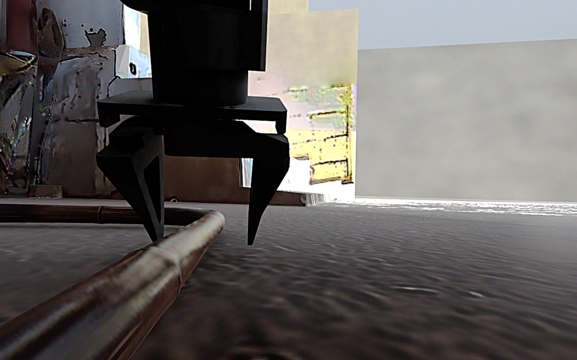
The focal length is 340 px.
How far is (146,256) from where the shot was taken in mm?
108

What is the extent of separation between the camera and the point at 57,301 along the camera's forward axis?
0.210ft

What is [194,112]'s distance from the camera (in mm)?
181

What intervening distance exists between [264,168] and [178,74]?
68mm

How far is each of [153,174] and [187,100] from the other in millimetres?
80

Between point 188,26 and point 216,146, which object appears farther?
point 216,146

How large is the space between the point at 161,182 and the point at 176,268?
0.453 ft

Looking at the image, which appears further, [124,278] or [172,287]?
[172,287]

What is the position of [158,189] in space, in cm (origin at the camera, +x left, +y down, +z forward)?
(9.2, 0.7, 23.8)

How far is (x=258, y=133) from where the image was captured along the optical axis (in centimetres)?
19.2

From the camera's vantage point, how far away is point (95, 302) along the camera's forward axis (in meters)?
0.067

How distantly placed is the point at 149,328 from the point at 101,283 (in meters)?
0.019

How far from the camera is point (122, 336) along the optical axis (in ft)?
0.222

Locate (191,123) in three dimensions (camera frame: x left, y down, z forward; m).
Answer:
(0.052, -0.030, 0.183)

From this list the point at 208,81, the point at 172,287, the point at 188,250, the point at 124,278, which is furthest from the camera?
the point at 208,81

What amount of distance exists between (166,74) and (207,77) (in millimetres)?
22

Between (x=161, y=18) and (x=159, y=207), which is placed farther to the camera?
(x=159, y=207)

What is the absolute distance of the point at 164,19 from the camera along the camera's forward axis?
0.163 meters

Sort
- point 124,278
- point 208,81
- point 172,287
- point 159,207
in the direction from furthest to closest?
point 159,207, point 208,81, point 172,287, point 124,278

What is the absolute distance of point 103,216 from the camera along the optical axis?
15.47 inches

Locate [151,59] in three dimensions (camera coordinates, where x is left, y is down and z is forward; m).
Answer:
(0.076, -0.067, 0.187)

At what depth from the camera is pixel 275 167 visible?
195mm
